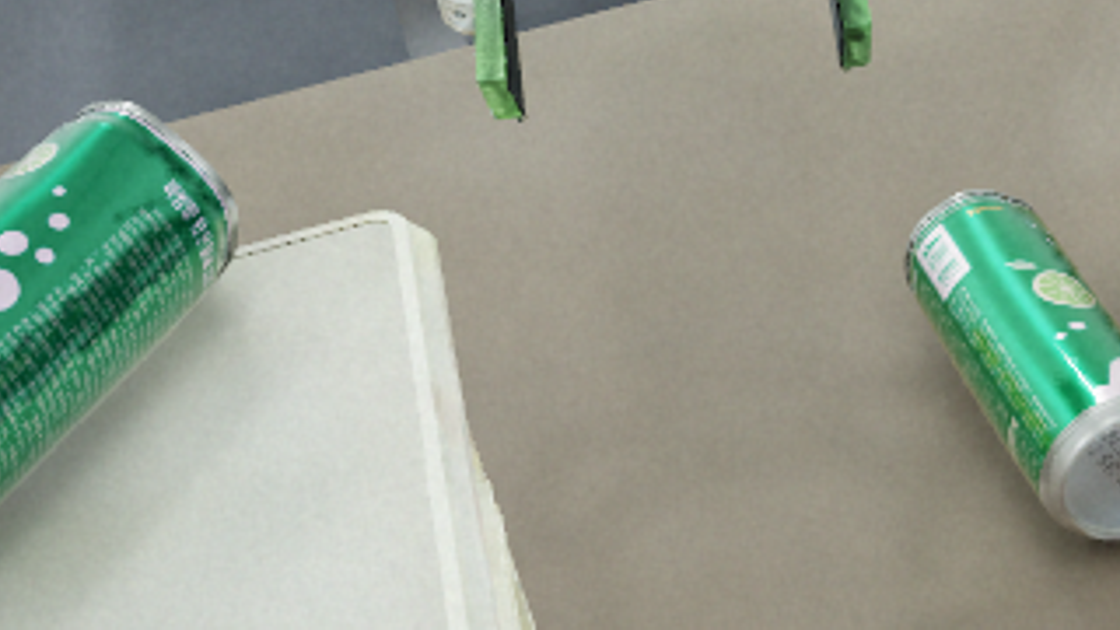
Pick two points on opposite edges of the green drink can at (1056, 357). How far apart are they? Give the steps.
Actual size ≈ 5.1 cm
Opposite edges: (984, 412), (1112, 316)
Size in the image = √((1112 − 984)² + (412 − 316)²) = 160 px
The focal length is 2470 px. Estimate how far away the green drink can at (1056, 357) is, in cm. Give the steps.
Depth = focal length × actual size ÷ size in the image = 2470 × 5.1 ÷ 160 = 78.7 cm
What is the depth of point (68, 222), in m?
0.54
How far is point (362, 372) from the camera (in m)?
0.56
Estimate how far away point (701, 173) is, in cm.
99.0
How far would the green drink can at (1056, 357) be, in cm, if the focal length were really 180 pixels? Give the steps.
Depth = focal length × actual size ÷ size in the image = 180 × 5.1 ÷ 160 = 5.7 cm
